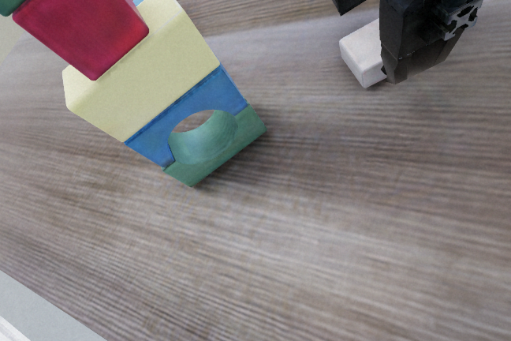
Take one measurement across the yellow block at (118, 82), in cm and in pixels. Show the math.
True size: about 5.9 cm
Edges: (78, 115), (193, 23)
Apparent size = sqrt((193 - 78)^2 + (115 - 23)^2) = 147 px
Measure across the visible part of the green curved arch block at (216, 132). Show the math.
True size: about 6.1 cm
Edges: (164, 172), (251, 107)
Apparent size = sqrt((251 - 164)^2 + (172 - 107)^2) = 109 px
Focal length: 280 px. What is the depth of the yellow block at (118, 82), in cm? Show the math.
Distance = focal length * true size / apparent size = 280 * 5.9 / 147 = 11.2 cm
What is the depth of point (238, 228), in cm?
15.7
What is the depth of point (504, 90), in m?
0.13
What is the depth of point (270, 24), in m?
0.22
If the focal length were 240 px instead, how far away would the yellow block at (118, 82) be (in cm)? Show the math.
Distance = focal length * true size / apparent size = 240 * 5.9 / 147 = 9.6 cm
